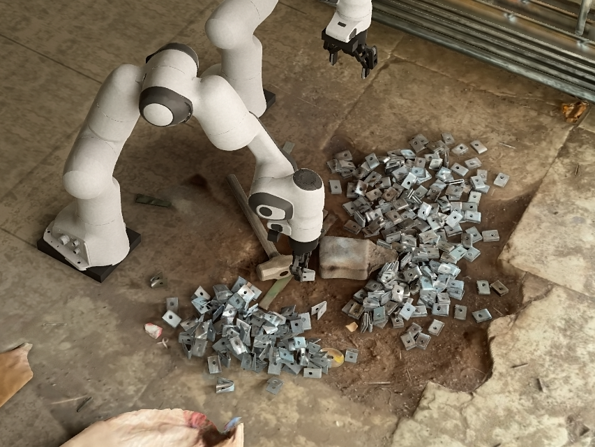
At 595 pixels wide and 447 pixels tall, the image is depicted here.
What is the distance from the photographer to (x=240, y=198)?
13.621 feet

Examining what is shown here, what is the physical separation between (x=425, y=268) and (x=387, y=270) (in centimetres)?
9.8

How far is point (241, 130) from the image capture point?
3587mm

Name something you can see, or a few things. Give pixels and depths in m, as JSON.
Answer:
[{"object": "grey block", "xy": [344, 257], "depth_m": 4.045}, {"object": "hammer", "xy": [278, 260], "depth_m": 4.018}]

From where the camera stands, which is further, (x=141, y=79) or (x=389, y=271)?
(x=389, y=271)

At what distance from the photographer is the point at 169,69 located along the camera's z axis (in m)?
3.52

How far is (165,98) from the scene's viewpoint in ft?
11.41

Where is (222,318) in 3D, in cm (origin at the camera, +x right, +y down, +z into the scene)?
(-18.5, 23.2, 388.5)

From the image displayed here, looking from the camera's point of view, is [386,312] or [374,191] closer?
[386,312]

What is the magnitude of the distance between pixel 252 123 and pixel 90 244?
582 mm

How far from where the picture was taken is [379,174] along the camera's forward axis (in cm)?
425.9

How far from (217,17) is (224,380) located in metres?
0.96

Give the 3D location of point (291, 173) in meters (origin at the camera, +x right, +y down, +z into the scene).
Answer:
(-0.013, -0.120, 3.801)

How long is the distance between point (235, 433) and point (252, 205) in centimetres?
53.9

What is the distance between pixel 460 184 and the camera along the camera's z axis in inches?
167.34

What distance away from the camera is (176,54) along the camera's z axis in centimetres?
356.2

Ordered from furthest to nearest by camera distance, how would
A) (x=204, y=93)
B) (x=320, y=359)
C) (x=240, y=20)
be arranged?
(x=240, y=20), (x=320, y=359), (x=204, y=93)

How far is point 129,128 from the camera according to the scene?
365.5 centimetres
